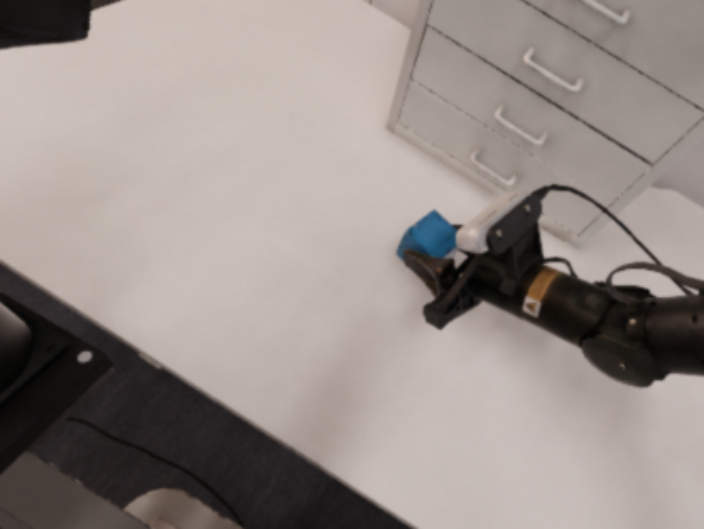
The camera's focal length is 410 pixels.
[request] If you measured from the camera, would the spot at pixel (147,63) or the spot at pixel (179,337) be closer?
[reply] spot at pixel (179,337)
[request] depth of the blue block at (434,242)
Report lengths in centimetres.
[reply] 43.1
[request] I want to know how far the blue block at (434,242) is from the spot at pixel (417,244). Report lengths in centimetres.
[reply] 1.9
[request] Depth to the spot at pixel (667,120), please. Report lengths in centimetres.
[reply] 36.7
